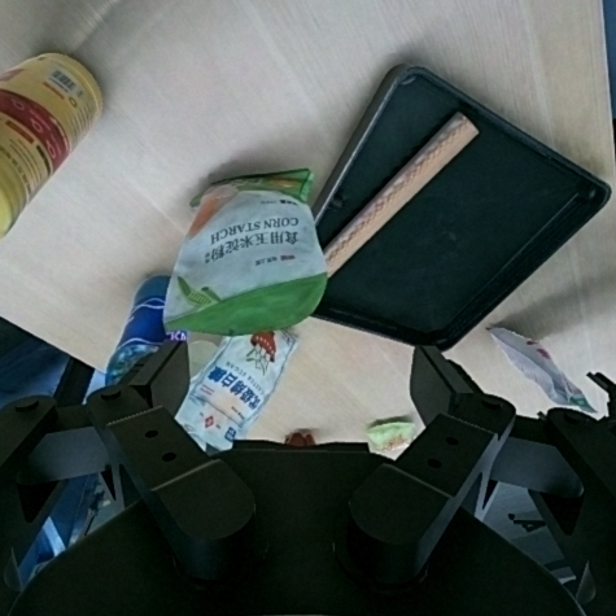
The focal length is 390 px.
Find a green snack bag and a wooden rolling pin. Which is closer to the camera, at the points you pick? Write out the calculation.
Green snack bag: at (381, 433), depth ≈ 74.7 cm
Wooden rolling pin: at (367, 219), depth ≈ 41.0 cm
Compare the depths: 41.0 < 74.7
Answer: wooden rolling pin
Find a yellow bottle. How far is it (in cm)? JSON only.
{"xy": [11, 132], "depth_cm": 21.5}
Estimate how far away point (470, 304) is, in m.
0.54
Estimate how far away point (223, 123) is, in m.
0.36
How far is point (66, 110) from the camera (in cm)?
27.0
